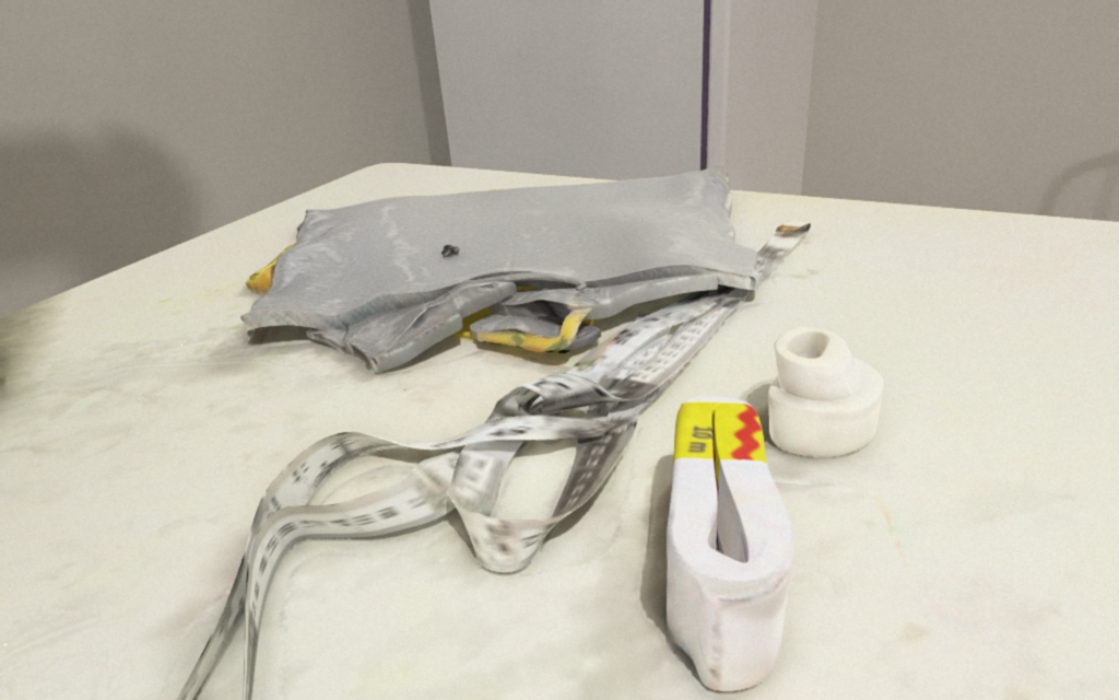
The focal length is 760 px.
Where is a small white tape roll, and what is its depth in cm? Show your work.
Position in the image: (823, 401)
Edge pixels: (818, 456), (832, 332)
Size in pixels = √((832 − 818)² + (456 − 332)²) = 125 px
Actual size ≈ 5.4 cm
Depth = focal length × actual size ÷ size in pixels = 760 × 5.4 ÷ 125 = 32.8 cm
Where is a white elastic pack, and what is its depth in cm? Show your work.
Position in the image: (723, 599)
Edge pixels: (666, 543), (794, 543)
Size in pixels = 794 − 666 = 128 px
Actual size ≈ 3.7 cm
Depth = focal length × actual size ÷ size in pixels = 760 × 3.7 ÷ 128 = 22.0 cm
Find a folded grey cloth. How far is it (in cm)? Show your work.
Position in the image: (582, 238)
Edge pixels: (253, 303), (735, 234)
Size in pixels = √((735 − 253)² + (303 − 234)²) = 487 px
Actual size ≈ 31.0 cm
Depth = focal length × actual size ÷ size in pixels = 760 × 31.0 ÷ 487 = 48.4 cm
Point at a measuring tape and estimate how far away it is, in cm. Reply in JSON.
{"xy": [440, 489], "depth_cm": 30.0}
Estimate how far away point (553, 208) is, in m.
0.587
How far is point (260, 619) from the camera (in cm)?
25.8
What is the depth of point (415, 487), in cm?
29.3
